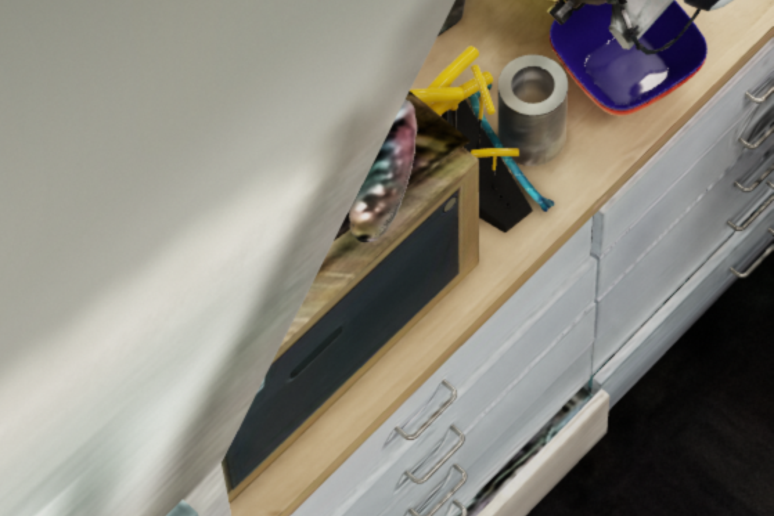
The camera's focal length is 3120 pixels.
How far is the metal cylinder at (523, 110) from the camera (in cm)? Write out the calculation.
Physical size ≈ 9.7 cm
Opposite edges: (498, 110), (565, 110)
Apparent size = 565 − 498 = 67 px
Depth = focal length × physical size ÷ apparent size = 3120 × 9.7 ÷ 67 = 451.7 cm
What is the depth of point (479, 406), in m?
4.75
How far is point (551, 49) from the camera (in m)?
4.69
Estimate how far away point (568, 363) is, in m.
4.95
